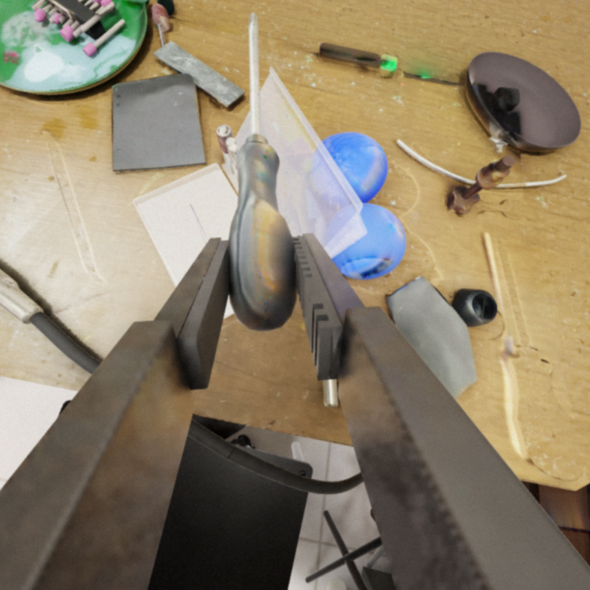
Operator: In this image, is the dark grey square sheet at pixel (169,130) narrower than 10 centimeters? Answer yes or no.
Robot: Yes.
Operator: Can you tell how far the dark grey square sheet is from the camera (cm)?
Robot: 19.7 centimeters.
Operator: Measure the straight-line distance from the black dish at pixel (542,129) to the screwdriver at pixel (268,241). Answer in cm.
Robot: 26.9 centimeters.
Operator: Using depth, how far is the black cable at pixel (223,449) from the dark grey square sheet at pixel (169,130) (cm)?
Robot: 21.0 centimeters.
